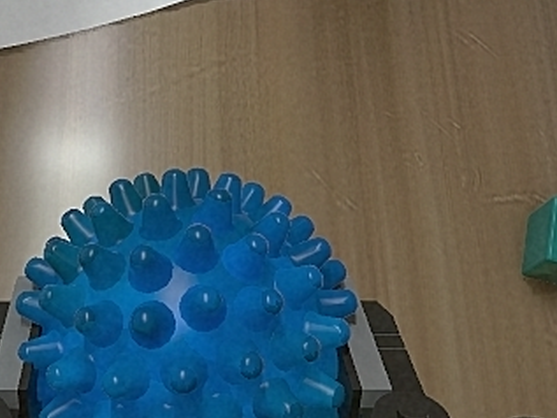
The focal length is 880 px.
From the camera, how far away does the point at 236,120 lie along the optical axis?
0.373 metres

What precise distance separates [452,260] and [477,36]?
105mm

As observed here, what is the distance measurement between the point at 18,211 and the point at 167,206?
0.214m

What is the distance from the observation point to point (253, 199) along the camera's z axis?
0.569 feet

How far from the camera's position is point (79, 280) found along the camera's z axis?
15.3 centimetres

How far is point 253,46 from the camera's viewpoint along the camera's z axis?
0.385m

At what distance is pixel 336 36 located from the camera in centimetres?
39.2

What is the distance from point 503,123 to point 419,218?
5.9cm

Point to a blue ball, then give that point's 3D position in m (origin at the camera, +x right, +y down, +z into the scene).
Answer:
[190, 322], at (-0.015, 0.019, 0.144)

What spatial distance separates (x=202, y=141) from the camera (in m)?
0.368

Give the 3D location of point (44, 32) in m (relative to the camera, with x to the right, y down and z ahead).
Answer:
(-0.102, -0.077, 0.371)

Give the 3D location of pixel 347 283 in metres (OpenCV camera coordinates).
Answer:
(0.013, 0.015, 0.179)

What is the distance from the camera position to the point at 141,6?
0.382 metres

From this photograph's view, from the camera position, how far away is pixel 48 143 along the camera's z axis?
1.175 feet
